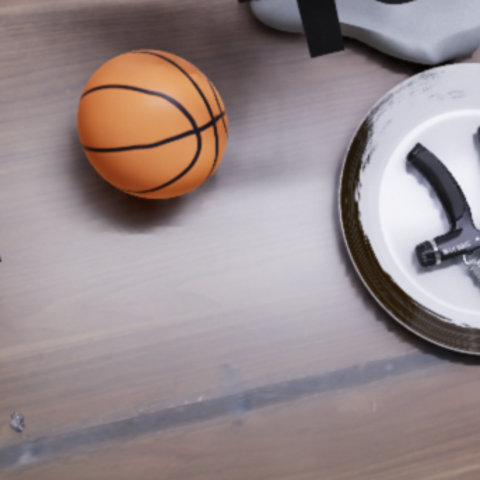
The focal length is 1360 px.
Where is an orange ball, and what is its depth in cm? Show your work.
Position in the image: (158, 129)
Endpoints: (76, 124), (227, 124)
Size in pixels = 227 - 76 = 151 px
Real size ~ 11.5 cm
Distance = focal length * real size / size in pixels = 1360 * 11.5 / 151 = 103.6 cm
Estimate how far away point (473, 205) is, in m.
1.195
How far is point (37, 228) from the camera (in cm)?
109.6
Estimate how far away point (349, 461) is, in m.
1.128
